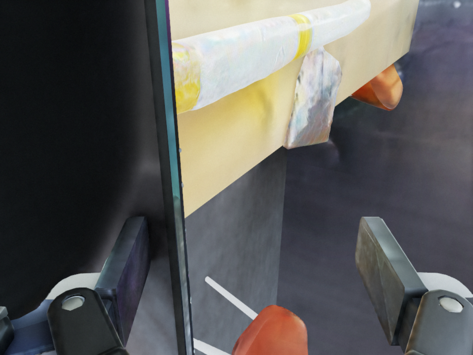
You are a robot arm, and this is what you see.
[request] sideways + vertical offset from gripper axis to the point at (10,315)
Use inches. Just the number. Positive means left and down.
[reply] 5.5, 3.6
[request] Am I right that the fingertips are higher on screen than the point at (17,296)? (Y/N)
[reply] Y
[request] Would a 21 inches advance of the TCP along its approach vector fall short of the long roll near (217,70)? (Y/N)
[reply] N
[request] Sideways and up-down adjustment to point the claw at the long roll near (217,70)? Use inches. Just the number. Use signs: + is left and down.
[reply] 1.0, -0.3
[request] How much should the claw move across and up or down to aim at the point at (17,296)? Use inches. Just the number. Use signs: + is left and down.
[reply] 5.0, 2.8
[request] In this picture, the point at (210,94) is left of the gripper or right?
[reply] left
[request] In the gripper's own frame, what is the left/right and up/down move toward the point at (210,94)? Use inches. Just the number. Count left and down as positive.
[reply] 1.3, 0.6
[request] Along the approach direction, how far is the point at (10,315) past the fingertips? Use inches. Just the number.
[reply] 1.7
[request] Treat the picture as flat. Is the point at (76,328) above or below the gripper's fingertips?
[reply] below
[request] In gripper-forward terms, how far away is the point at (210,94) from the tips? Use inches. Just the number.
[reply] 10.6
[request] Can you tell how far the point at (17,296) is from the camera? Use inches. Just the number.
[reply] 8.0
